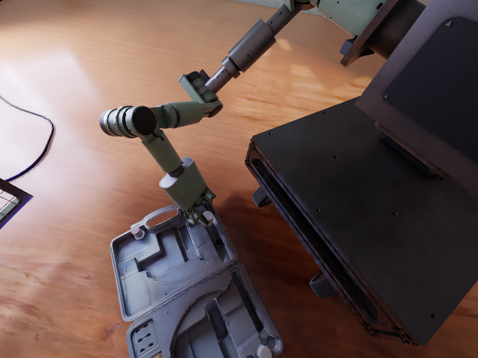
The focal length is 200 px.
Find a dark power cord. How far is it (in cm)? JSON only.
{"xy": [35, 162], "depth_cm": 88.5}
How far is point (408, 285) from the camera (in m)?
0.378
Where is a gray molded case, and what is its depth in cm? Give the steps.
Pixel: (179, 296)
Opposite edges: (125, 337), (266, 308)
Size in pixels = sqrt((266 - 125)**2 + (337 - 308)**2) = 144 px
Real size ~ 38.8 cm
Depth = focal length * real size / size in pixels = 200 * 38.8 / 144 = 53.9 cm
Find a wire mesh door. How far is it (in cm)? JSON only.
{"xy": [9, 188], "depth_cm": 58.8}
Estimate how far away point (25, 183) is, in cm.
83.3
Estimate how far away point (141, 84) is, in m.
1.292
